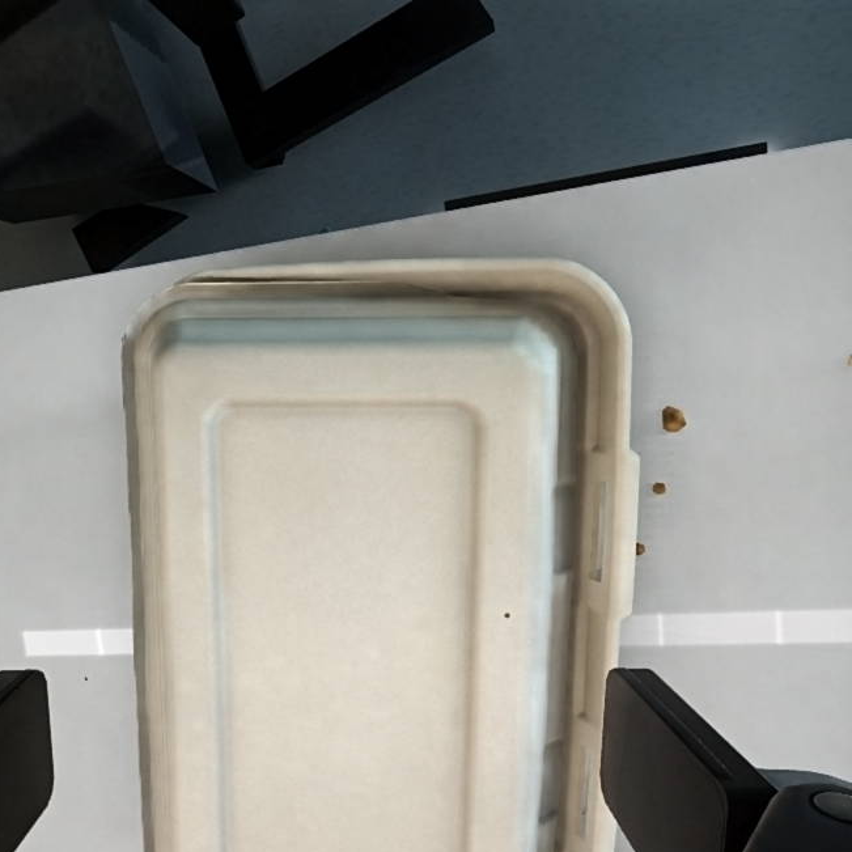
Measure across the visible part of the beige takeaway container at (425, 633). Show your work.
True size: about 15.7 cm
Edge pixels: (133, 644), (620, 626)
Size in pixels = sqrt((620 - 133)^2 + (644 - 626)^2) = 487 px
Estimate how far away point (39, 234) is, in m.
1.252
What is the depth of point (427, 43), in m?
0.961
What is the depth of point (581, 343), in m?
0.219
